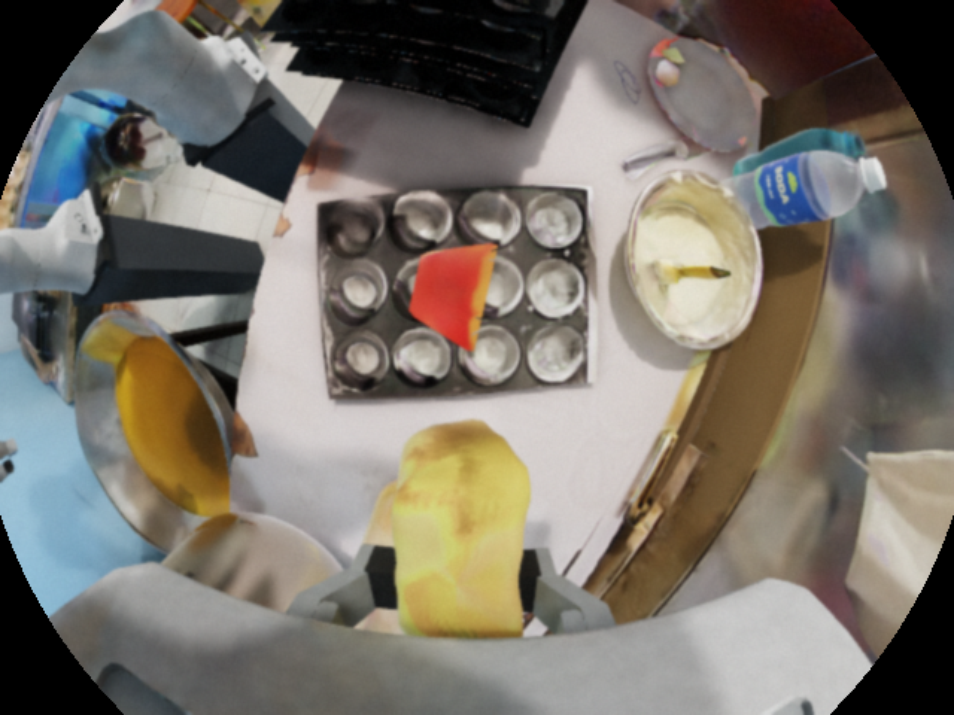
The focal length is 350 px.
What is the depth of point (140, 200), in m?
0.86
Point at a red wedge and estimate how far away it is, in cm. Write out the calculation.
Location: (446, 309)
Opposite edges: (440, 333), (460, 247)
Size in pixels = √((460 - 440)² + (333 - 247)²) = 88 px
Actual size ≈ 10.4 cm
Depth = focal length × actual size / size in pixels = 350 × 10.4 / 88 = 41.4 cm
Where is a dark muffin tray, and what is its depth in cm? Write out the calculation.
Location: (382, 346)
Opposite edges: (453, 189), (463, 394)
Size in pixels = √((463 - 453)² + (394 - 189)²) = 205 px
Actual size ≈ 24.9 cm
Depth = focal length × actual size / size in pixels = 350 × 24.9 / 205 = 42.5 cm
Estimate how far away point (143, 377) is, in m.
0.54
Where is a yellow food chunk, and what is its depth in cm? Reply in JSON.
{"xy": [459, 468], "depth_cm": 8.6}
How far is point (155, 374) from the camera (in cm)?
53.5
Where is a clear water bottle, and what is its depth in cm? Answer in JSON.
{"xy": [808, 176], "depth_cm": 21.2}
